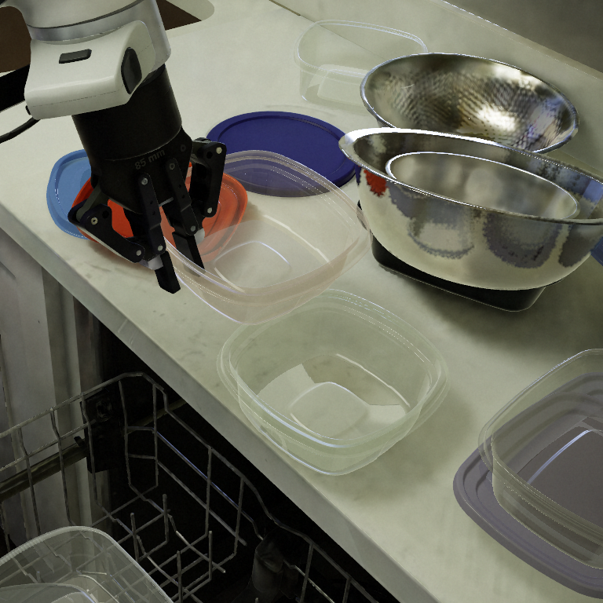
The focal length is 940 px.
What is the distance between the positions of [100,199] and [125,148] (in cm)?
4.8

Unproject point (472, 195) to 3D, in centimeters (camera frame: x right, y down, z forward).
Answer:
(18.3, -11.3, 101.0)

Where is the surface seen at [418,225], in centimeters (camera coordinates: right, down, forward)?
(10.2, -6.6, 82.1)

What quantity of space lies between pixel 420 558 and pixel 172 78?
0.80 meters

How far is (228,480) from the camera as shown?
1.48 metres

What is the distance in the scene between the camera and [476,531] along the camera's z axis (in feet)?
2.40

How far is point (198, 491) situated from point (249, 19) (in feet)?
2.39

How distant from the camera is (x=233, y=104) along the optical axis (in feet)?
4.06

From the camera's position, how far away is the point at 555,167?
99.2 centimetres

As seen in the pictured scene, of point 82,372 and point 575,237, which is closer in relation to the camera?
point 575,237

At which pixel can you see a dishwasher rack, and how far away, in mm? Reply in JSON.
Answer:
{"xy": [267, 568], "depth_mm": 1054}

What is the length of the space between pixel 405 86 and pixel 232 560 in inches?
31.75

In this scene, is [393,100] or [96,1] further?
[393,100]

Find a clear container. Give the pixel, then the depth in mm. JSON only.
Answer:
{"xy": [272, 376], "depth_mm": 844}

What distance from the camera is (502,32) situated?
122.1 cm

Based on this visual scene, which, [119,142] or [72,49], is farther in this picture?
[119,142]

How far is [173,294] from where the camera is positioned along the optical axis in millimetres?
922

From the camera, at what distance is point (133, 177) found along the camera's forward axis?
688 millimetres

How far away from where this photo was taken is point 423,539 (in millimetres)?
721
